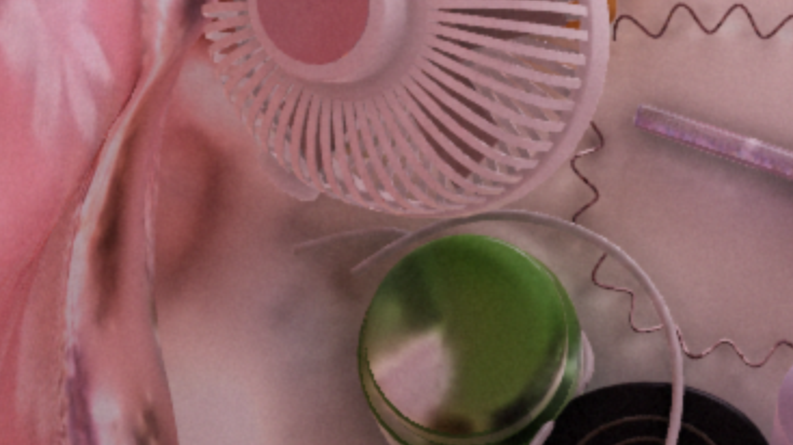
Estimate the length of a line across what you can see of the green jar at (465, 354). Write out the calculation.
Physical size ≈ 7.0 cm
Edges: (378, 287), (550, 421)
Size in the image = √((550 - 378)² + (421 - 287)²) = 218 px
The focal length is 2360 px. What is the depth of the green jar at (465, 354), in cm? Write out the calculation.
Distance from the camera = focal length · physical size / size in the image = 2360 · 7.0 / 218 = 75.8 cm
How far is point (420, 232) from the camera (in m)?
0.79
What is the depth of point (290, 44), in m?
0.68
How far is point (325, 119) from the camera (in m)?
0.69
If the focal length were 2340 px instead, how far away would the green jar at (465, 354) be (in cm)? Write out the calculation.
Distance from the camera = focal length · physical size / size in the image = 2340 · 7.0 / 218 = 75.1 cm
